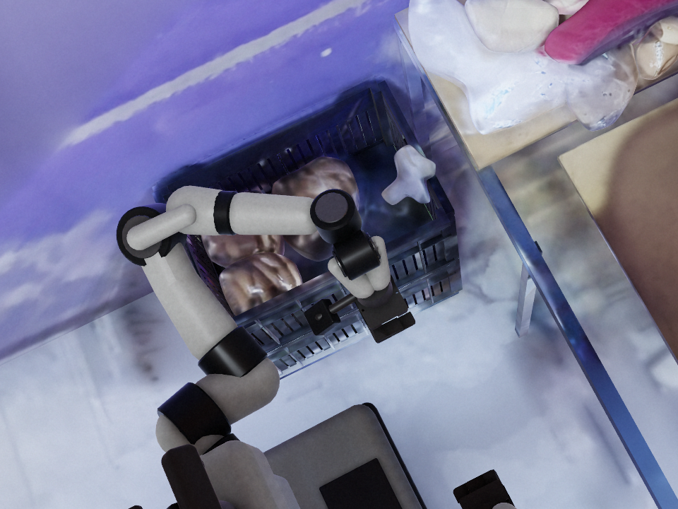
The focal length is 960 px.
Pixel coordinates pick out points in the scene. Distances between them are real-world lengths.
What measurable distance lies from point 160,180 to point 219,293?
11.96 inches

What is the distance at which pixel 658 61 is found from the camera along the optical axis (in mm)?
1684

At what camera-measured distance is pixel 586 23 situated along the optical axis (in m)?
1.685

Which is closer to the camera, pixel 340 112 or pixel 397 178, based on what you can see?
pixel 397 178

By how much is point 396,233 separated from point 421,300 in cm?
26.3

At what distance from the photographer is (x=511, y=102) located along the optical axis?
171.3 cm

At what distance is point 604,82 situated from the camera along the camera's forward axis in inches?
66.71

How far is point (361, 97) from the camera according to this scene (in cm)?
205.9

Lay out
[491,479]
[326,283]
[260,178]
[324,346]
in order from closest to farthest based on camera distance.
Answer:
[491,479], [326,283], [260,178], [324,346]

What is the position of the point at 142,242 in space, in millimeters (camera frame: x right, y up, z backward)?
(-281, 17, -1369)

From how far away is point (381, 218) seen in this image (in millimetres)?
2244

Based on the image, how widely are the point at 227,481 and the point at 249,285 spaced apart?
72.9 centimetres

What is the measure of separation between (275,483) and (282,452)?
86.1cm

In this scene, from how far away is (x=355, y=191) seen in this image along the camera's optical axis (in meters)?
2.119

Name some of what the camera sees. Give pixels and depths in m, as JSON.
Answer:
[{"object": "bagged pale bread", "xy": [655, 60], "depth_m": 1.684}, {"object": "crumpled plastic bag", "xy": [598, 83], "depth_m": 1.695}, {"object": "white plastic bag", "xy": [467, 61], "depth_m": 1.716}]

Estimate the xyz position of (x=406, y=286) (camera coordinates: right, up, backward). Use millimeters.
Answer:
(155, -74, -2200)

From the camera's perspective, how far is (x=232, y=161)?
6.777 feet

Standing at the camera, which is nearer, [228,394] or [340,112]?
[228,394]
